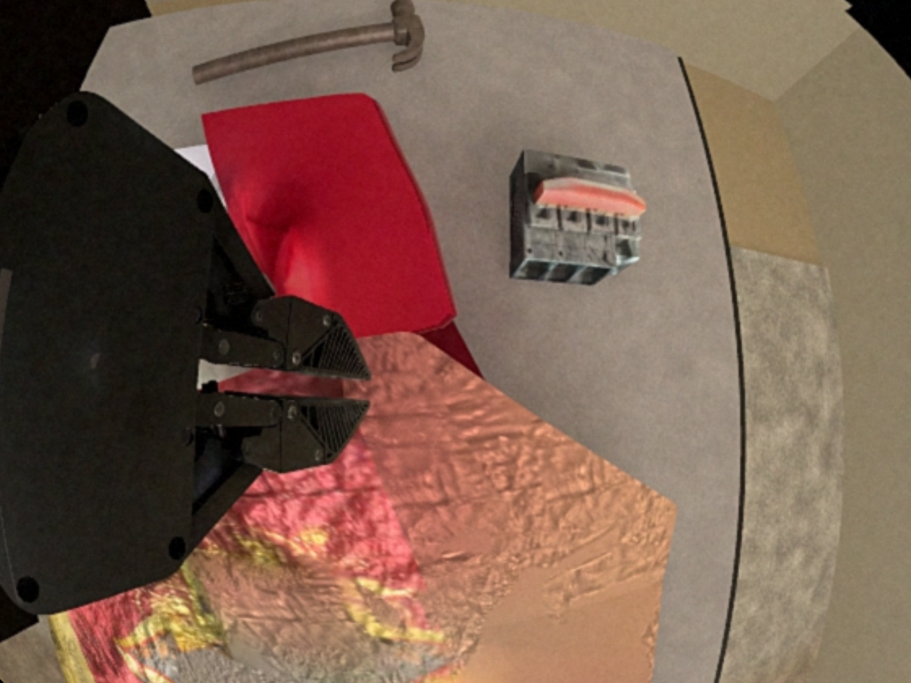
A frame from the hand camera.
Where does the grey blocky component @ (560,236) sit laterally compared with the fingertips? (in cm)
11.0 centimeters to the right
Going 10 centimeters along the direction the fingers point: short of the grey blocky component still?
Yes
